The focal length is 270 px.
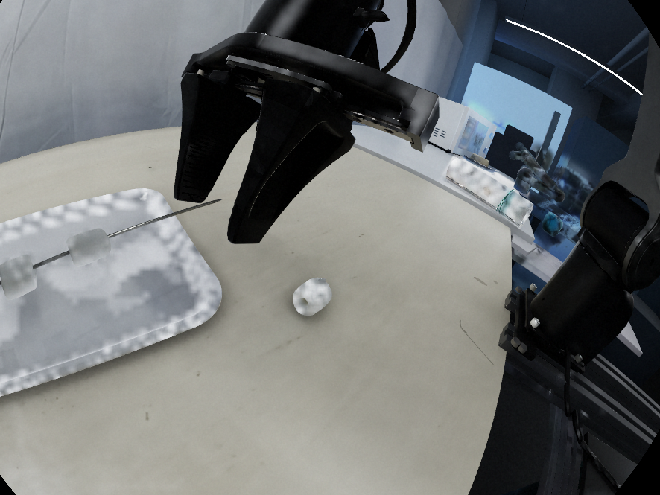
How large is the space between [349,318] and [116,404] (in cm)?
16.6

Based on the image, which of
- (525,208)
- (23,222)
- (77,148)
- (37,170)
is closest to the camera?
(23,222)

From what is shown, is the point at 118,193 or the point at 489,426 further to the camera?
the point at 118,193

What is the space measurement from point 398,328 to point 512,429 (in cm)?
127.0

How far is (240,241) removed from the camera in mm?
122

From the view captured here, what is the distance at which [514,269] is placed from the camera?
1.373 meters

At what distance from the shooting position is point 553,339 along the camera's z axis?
0.184 meters

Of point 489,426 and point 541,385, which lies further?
point 541,385

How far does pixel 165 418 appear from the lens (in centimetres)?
10.0

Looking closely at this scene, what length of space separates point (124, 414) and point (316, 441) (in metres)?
0.102

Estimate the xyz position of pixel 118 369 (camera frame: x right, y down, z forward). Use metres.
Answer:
(-0.117, 0.070, 0.109)

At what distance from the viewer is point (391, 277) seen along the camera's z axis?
255 mm

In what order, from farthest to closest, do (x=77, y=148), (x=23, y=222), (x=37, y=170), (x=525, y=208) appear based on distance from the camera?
(x=525, y=208), (x=77, y=148), (x=37, y=170), (x=23, y=222)

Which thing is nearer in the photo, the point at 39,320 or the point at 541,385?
the point at 39,320

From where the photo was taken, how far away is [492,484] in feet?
2.051

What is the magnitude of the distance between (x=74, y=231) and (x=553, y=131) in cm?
182.5

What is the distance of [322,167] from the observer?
0.424 ft

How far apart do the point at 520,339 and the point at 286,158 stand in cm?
24.1

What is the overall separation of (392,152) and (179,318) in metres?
0.718

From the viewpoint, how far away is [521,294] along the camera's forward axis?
0.847 ft

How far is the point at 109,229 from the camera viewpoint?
0.186m

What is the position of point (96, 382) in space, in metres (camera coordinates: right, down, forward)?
(-0.126, 0.076, 0.096)

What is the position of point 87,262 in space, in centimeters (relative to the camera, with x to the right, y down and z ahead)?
(-14.4, 1.0, 11.6)
